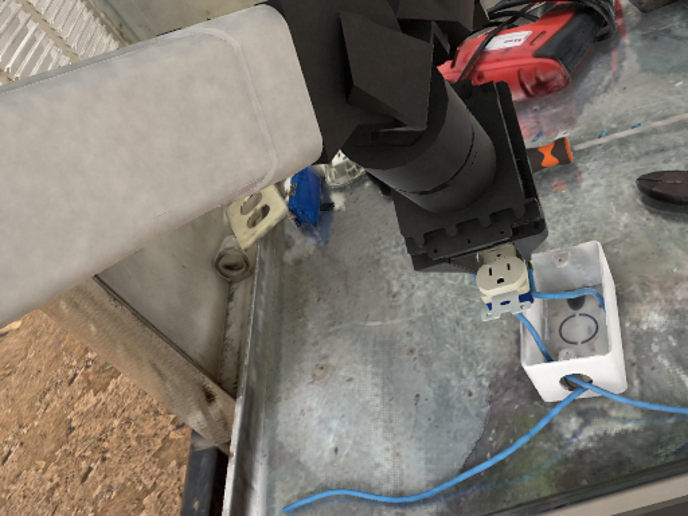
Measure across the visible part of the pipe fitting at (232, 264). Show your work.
Actual size ≈ 4.1 cm
Edges: (223, 245), (239, 277)
Size in pixels = √((239 − 223)² + (277 − 245)²) = 36 px
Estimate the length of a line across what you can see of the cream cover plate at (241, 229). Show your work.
Actual size ≈ 7.3 cm
Edges: (233, 231), (281, 196)
Size in pixels = √((281 − 233)² + (231 − 196)²) = 59 px
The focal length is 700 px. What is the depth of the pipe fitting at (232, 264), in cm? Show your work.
Distance from the camera = focal length × actual size / size in pixels = 700 × 4.1 / 36 = 79.7 cm
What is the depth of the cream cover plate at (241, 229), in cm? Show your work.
Distance from the camera = focal length × actual size / size in pixels = 700 × 7.3 / 59 = 86.6 cm
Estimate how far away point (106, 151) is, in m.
0.187
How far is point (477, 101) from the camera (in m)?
0.406
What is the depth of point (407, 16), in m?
0.297
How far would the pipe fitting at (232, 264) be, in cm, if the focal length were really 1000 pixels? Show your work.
Distance from the camera = focal length × actual size / size in pixels = 1000 × 4.1 / 36 = 113.9 cm
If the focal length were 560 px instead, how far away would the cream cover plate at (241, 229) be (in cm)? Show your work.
Distance from the camera = focal length × actual size / size in pixels = 560 × 7.3 / 59 = 69.3 cm
